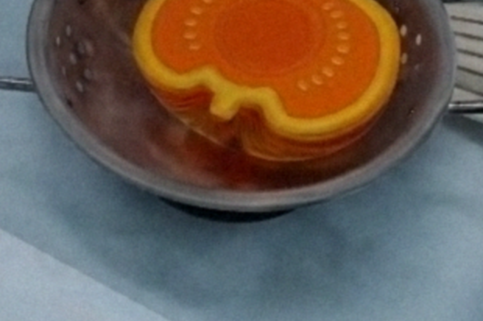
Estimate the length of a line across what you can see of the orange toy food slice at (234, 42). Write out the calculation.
True size ~ 6.3 cm
Endpoints: (145, 5), (386, 106)
Apparent size = sqrt((386 - 145)**2 + (106 - 5)**2) = 261 px
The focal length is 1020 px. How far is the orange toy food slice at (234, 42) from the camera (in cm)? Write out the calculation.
Distance = focal length * true size / apparent size = 1020 * 6.3 / 261 = 24.6 cm
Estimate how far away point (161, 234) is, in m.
0.248
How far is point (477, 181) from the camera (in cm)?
26.1
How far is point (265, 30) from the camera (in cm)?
23.9
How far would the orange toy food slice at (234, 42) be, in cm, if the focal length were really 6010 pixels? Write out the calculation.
Distance = focal length * true size / apparent size = 6010 * 6.3 / 261 = 145.1 cm
